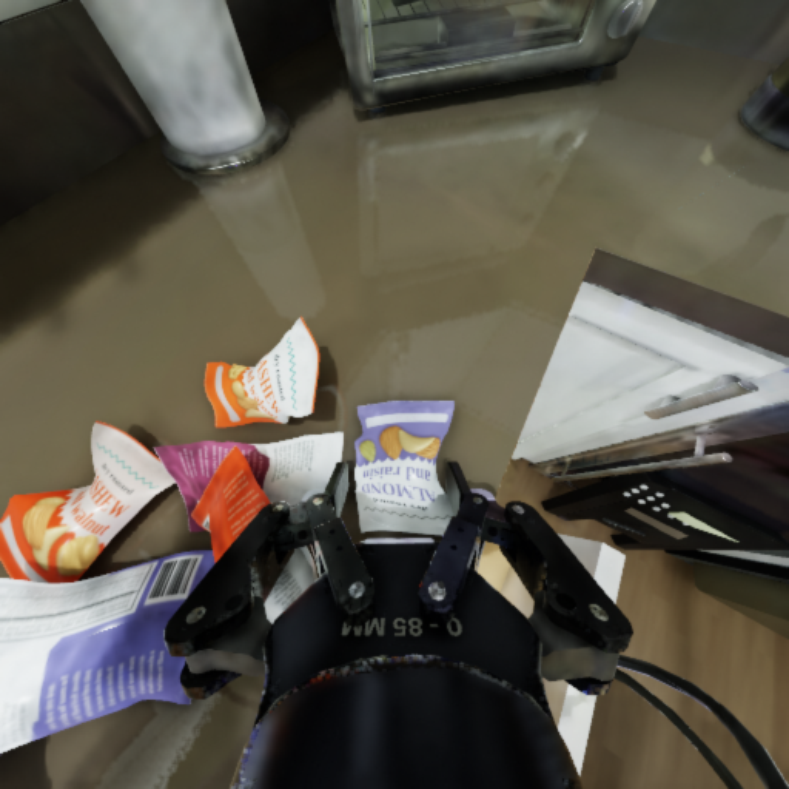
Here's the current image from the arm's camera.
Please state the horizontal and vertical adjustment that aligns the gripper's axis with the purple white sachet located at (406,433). right 0.007 m and up 0.024 m
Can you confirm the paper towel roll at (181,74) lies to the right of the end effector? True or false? false
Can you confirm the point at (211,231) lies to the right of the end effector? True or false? false
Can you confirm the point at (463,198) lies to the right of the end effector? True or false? true
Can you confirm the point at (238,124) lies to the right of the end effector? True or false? false
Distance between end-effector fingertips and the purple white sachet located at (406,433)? 0.026 m
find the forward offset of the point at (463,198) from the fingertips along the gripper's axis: 0.204 m
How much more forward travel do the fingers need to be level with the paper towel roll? 0.173 m
